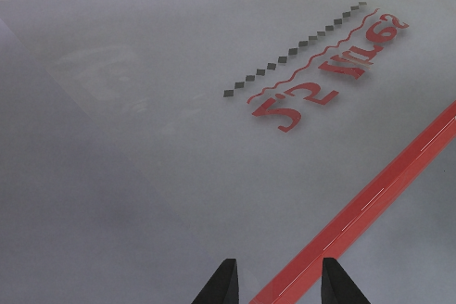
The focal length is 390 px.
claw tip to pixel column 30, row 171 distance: 5.8 inches
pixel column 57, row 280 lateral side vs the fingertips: left
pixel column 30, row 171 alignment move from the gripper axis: left: 4.7 inches and down: 0.7 inches
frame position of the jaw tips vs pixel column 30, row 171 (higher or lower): lower
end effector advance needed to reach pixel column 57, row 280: 1.6 inches
